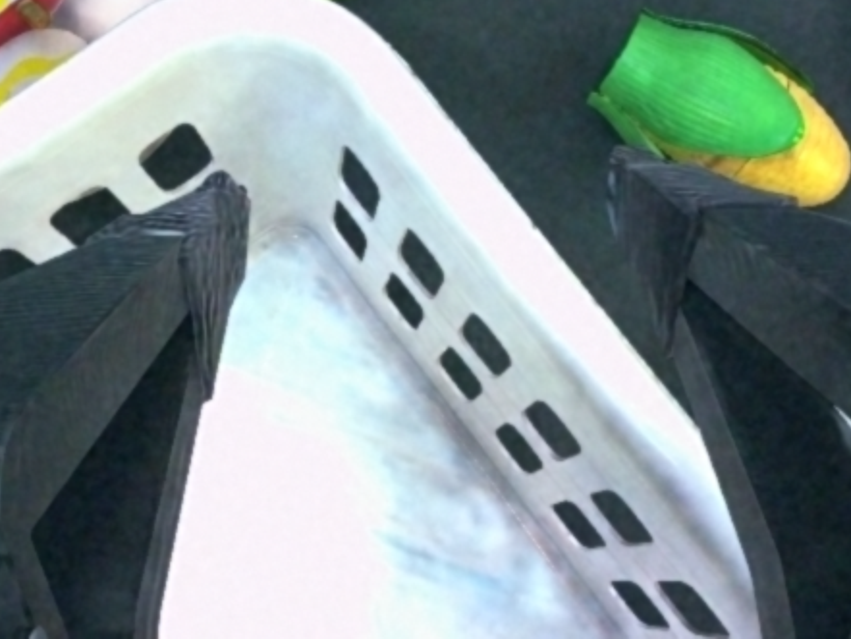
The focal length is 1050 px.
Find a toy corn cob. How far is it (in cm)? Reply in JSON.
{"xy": [697, 105], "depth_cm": 29.8}
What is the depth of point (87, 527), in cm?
11.3
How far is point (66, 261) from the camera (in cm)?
11.4
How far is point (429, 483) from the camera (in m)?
0.307
